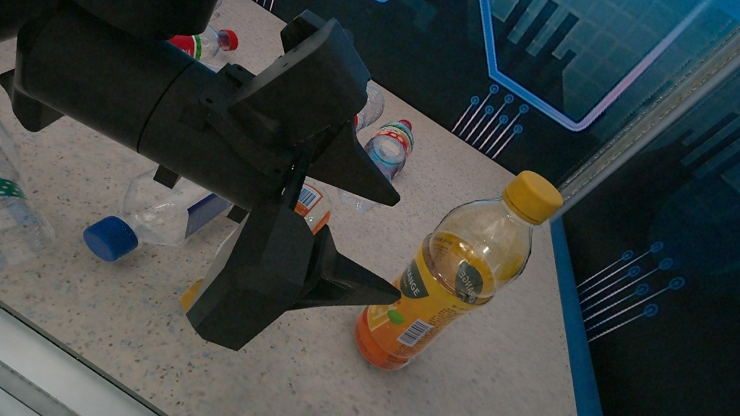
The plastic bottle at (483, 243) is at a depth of 20.2 centimeters.
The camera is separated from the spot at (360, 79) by 15.6 centimeters.
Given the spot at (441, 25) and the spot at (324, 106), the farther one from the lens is the spot at (441, 25).
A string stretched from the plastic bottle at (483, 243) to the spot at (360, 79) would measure 11.7 centimeters.
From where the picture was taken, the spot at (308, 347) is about 28.3 centimeters away.
